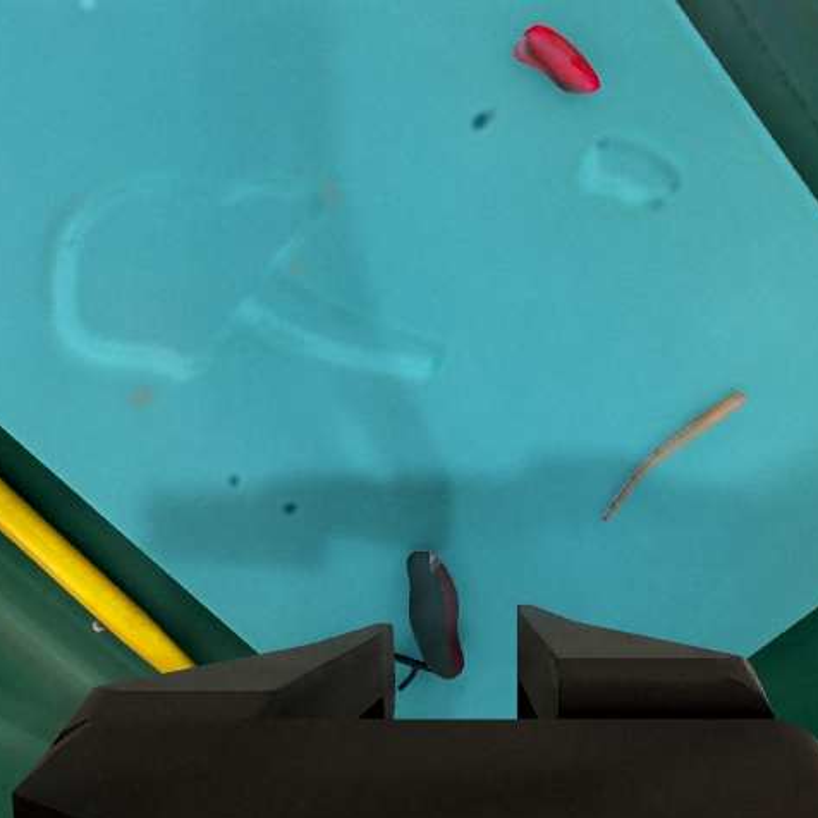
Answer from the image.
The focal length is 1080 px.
* **side shift to align with the dark elongated strip located at [432, 607]:** left: 0.006 m
* **side shift to align with point [808, 698]:** right: 0.073 m
* **side shift to align with point [212, 372]:** left: 0.042 m
* **side shift to align with point [234, 511]:** left: 0.041 m
* **the dark elongated strip located at [432, 607] distance along gripper axis:** 0.022 m
* **TCP to point [234, 511] along tool axis:** 0.022 m
* **depth at point [808, 698]:** 0.231 m
* **point [212, 372] forward offset from the gripper tips along the gripper's axis:** 0.019 m
